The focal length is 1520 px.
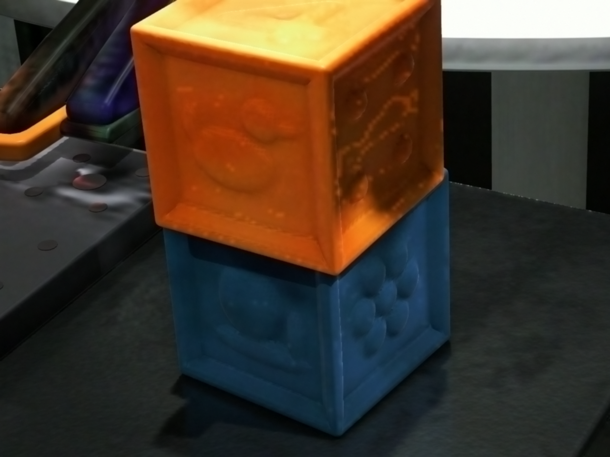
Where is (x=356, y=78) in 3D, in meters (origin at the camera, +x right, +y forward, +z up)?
(0.011, 0.340, 0.034)

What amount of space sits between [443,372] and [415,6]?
10.7cm

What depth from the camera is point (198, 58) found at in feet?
1.122

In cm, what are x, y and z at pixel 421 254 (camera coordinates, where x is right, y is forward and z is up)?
(3.1, 40.1, -0.7)

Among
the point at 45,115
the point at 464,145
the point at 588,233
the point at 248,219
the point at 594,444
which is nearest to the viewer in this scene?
the point at 248,219

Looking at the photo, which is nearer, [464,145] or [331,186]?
[331,186]

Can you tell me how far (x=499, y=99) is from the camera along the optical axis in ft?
3.853

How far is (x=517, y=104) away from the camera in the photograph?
116.1 cm

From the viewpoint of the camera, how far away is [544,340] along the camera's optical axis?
419mm

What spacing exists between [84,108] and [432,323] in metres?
0.149

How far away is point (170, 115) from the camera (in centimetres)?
35.8

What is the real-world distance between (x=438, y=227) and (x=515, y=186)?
0.803 m

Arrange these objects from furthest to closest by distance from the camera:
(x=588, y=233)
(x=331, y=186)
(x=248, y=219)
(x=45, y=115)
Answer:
(x=45, y=115) → (x=588, y=233) → (x=248, y=219) → (x=331, y=186)

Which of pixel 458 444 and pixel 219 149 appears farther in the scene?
pixel 458 444

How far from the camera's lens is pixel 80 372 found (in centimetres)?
41.8

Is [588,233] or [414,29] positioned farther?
[588,233]

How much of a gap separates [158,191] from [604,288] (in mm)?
144

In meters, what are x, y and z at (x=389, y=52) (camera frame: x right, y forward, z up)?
(0.020, 0.351, 0.041)

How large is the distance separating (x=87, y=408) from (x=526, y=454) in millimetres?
116

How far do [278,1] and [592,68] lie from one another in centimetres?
31.5

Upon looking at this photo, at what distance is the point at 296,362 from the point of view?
0.384 m

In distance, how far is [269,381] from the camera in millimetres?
396

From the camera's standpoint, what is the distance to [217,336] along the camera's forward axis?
1.316 feet
